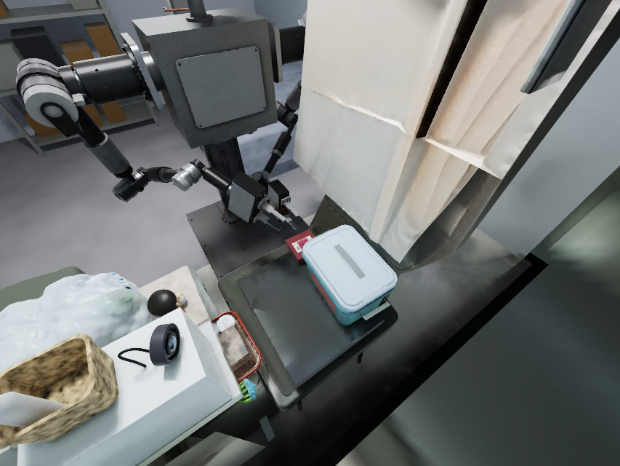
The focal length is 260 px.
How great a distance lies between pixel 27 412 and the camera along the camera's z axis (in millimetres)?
317

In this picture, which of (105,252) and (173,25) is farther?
(105,252)

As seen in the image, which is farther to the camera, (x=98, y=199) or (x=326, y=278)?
(x=98, y=199)

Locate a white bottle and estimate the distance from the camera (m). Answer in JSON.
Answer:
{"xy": [1, 408], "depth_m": 0.295}

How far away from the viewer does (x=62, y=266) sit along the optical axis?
1.672 metres

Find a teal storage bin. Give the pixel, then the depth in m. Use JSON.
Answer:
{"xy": [339, 314], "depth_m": 0.793}

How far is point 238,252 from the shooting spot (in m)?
1.262

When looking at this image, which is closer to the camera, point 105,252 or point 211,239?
point 211,239

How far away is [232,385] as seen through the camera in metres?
0.562

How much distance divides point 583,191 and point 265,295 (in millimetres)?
1588

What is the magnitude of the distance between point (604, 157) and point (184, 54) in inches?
67.05

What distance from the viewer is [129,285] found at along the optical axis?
0.591 m

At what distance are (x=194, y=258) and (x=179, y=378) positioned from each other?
4.592ft

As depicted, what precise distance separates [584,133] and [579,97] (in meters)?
0.159

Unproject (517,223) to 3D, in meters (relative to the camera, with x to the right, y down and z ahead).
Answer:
(1.273, -0.058, 1.593)

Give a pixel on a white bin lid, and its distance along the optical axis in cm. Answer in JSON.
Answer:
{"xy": [350, 269], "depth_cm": 78.5}

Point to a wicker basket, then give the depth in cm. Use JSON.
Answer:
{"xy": [70, 371], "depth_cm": 40.7}

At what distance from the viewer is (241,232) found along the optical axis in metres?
1.342

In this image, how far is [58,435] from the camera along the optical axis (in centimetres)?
35.9

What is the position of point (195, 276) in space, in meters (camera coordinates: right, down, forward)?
(-0.348, 0.133, 0.811)

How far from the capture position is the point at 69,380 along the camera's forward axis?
15.83 inches

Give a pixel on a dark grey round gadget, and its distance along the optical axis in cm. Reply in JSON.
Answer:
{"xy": [161, 335], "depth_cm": 39.2}
